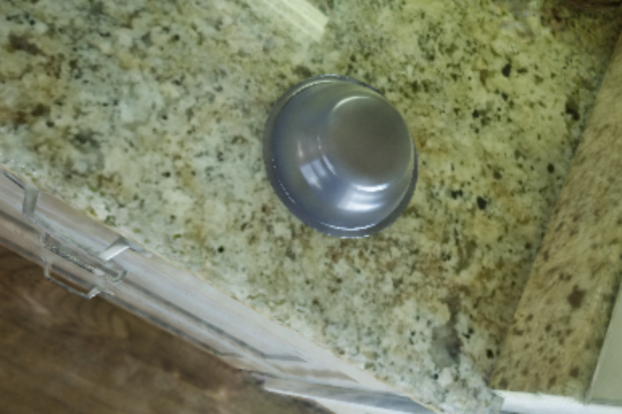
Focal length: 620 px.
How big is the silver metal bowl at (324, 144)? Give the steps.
Actual size ≈ 14.0 cm
Opposite edges: (280, 96), (399, 215)
Size in pixels = √((399 - 280)² + (215 - 96)²) = 168 px
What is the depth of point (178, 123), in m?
0.458
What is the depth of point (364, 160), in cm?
47.1
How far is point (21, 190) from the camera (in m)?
0.537
